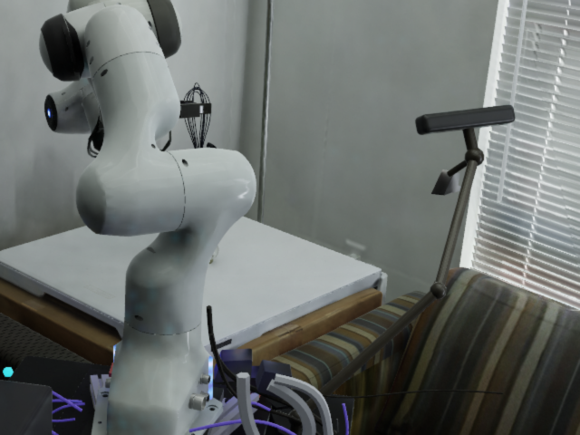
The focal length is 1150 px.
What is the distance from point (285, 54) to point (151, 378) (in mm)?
1660

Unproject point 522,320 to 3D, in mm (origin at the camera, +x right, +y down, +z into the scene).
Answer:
(453, 200, 2245)

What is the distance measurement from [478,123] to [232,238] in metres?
0.93

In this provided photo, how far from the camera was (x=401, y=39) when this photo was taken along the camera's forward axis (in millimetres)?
2845

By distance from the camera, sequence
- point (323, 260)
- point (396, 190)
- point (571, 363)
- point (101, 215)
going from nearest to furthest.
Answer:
point (101, 215), point (571, 363), point (323, 260), point (396, 190)

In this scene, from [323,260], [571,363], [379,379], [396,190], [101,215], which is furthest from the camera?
[396,190]

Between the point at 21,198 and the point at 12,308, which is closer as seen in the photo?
the point at 12,308

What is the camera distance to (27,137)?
269.7 centimetres

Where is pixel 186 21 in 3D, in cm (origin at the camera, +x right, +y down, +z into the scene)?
(-26.9, -50.8, 298.3)

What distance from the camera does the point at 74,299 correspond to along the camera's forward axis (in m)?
2.28

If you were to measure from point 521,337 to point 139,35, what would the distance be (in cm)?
101.6

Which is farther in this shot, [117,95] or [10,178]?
[10,178]

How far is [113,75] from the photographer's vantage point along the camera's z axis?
1599mm

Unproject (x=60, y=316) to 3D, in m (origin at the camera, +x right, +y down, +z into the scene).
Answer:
(-0.456, 0.197, 2.287)

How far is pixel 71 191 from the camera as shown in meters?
2.85

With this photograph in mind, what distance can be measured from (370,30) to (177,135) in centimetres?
59.1

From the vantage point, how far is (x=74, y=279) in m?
2.36

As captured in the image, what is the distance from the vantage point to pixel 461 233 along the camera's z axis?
112.29 inches

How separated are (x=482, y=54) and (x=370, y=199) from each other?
51.9cm

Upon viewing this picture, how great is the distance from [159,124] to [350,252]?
1.56 m

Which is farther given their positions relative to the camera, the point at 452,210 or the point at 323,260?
the point at 452,210

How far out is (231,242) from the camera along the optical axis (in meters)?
2.61

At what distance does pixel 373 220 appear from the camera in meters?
3.02
